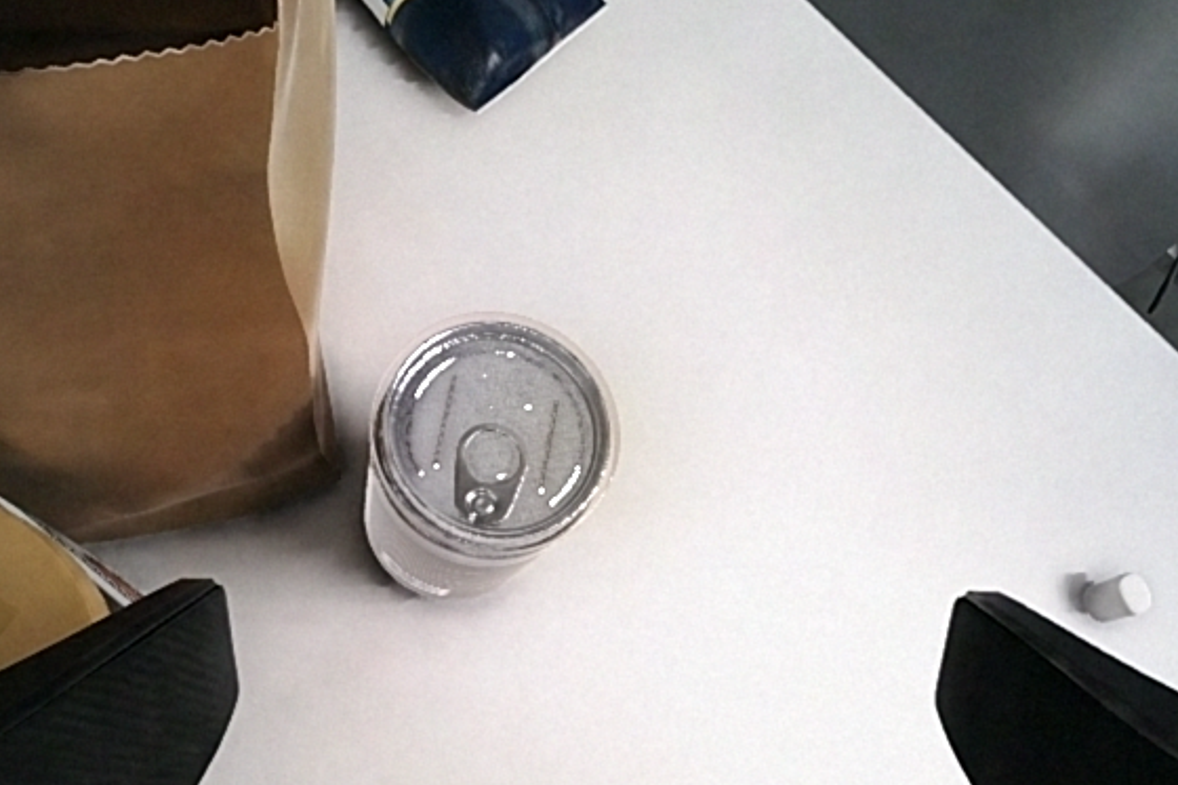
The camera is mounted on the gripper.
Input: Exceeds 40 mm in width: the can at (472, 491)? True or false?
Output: true
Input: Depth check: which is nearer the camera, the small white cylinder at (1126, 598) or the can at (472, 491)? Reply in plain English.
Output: From the camera's viewpoint, the closer of the small white cylinder at (1126, 598) and the can at (472, 491) is the can.
